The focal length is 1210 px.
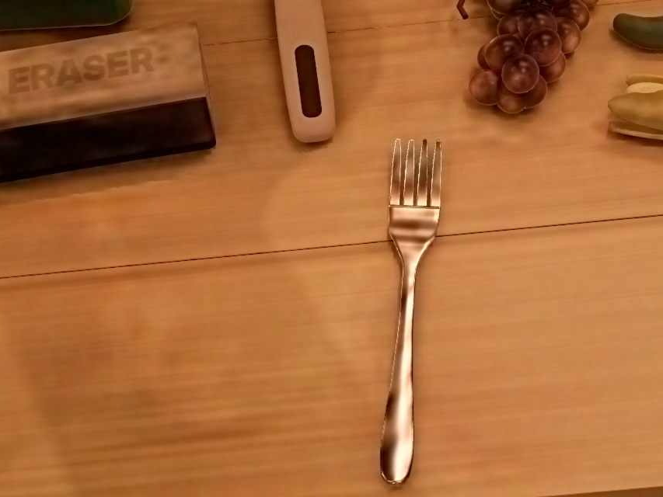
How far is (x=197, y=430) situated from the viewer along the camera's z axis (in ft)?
1.858

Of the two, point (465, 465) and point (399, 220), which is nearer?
point (465, 465)

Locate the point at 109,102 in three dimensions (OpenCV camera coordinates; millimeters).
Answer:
(-115, -76, 630)

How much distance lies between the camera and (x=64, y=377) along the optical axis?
1.926ft

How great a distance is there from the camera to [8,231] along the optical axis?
63.9cm

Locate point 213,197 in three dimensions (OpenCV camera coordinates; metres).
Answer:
(-0.063, -0.027, 0.643)

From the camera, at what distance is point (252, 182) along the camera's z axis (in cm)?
64.6

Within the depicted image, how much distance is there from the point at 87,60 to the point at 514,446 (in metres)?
0.303

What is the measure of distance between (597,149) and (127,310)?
26.1 cm

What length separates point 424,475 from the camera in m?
0.546

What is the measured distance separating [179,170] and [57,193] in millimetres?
67

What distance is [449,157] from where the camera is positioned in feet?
2.124

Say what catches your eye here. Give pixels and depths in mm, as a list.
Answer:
- eraser [42, 131]: 628 mm
- metal utensil [415, 223]: 621 mm

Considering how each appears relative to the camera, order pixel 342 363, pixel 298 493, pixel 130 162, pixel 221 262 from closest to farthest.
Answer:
pixel 298 493 < pixel 342 363 < pixel 221 262 < pixel 130 162

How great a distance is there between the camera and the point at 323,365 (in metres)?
0.581

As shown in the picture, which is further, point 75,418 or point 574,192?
point 574,192

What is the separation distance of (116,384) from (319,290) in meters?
0.110

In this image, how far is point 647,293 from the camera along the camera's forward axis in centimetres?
59.2
